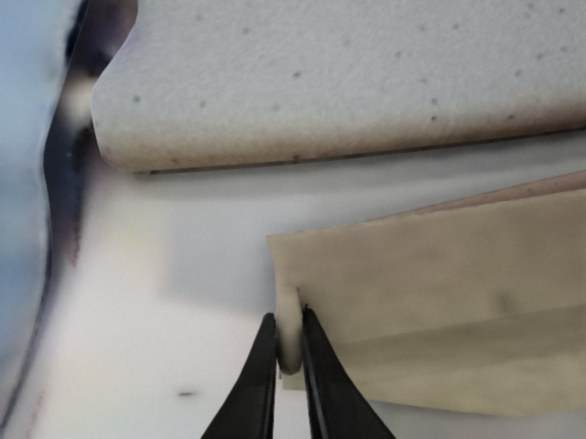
Q1. Please verify whether the lens is less than 0.05 m from pixel column 488, row 313. Answer yes or no.
A1. No.

Q2. Need depth of pixel column 478, row 345 from the camera.
A2. 0.103 m.

Q3. Camera-to-pixel column 469, row 374 range?
A3. 0.113 m.

Q4. Range to pixel column 491, row 321?
A4. 0.096 m.

Q5. how far is it pixel column 195, row 37 to pixel column 491, row 321
A5. 0.167 m.

Q6. So how far is pixel column 469, row 374 from pixel column 478, row 345?
A6. 0.022 m.

Q7. How much distance separates the camera from pixel column 195, row 37?
A7. 0.095 m.

Q8. What's the z-distance of pixel column 574, row 283 from the camera?
A8. 0.091 m.

